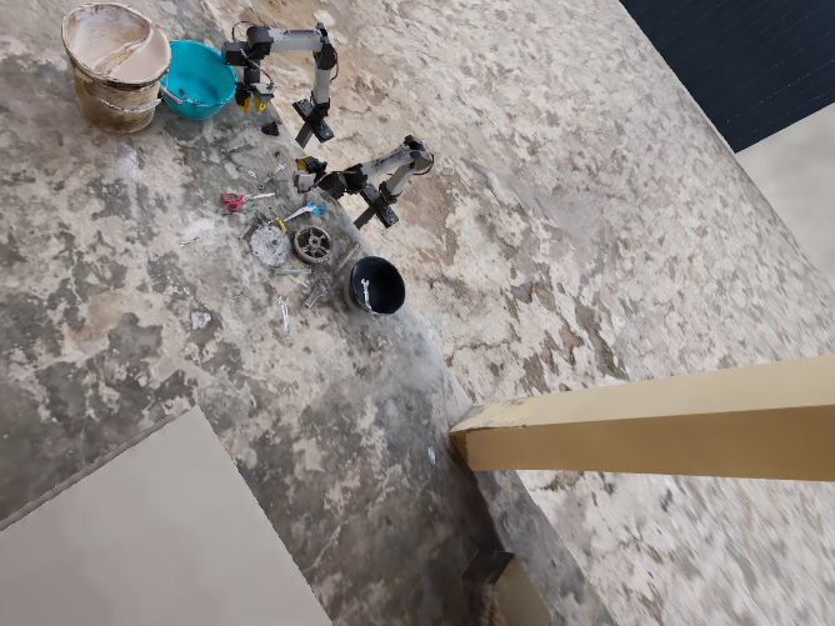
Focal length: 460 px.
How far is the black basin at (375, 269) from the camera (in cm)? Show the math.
Real size ~ 21.2 cm
Opposite edges: (372, 313), (383, 258)
Apparent size = sqrt((383 - 372)**2 + (313 - 258)**2) = 56 px
Depth = focal length * real size / apparent size = 460 * 21.2 / 56 = 174.1 cm
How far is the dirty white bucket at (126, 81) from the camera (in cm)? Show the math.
Real size ~ 29.9 cm
Opposite edges: (73, 77), (171, 52)
Apparent size = sqrt((171 - 73)**2 + (77 - 52)**2) = 101 px
Depth = focal length * real size / apparent size = 460 * 29.9 / 101 = 136.2 cm
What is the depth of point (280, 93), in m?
2.609
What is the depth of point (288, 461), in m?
1.401
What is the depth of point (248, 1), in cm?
284.8
